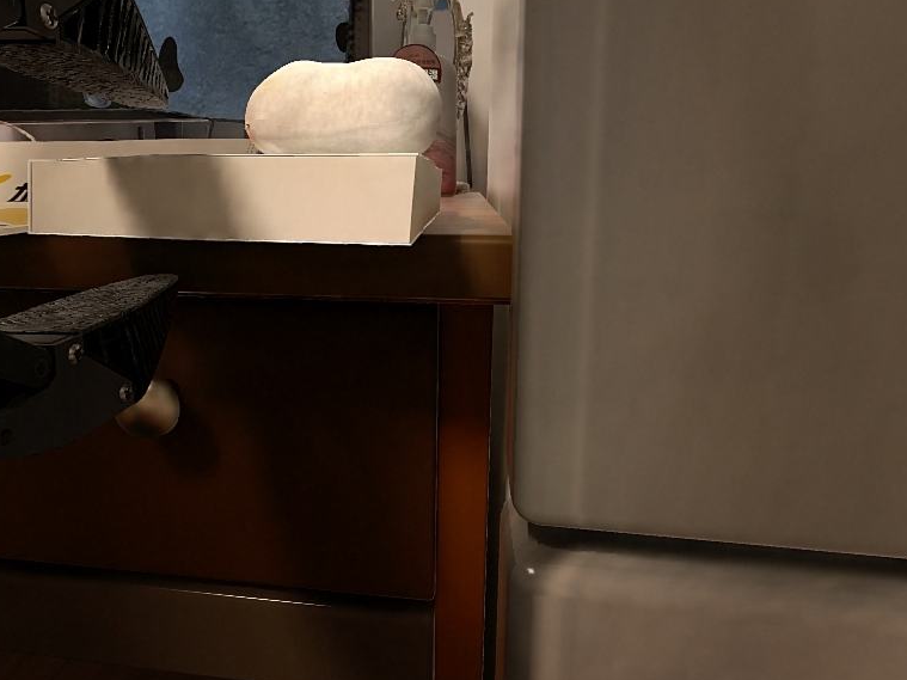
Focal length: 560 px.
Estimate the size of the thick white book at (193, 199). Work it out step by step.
Real size: about 13.8 cm
Opposite edges: (27, 199), (440, 199)
Size in pixels = 440 - 27 = 413 px
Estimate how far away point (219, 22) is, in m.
0.616
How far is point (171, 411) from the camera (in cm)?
22.1
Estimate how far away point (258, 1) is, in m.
0.615
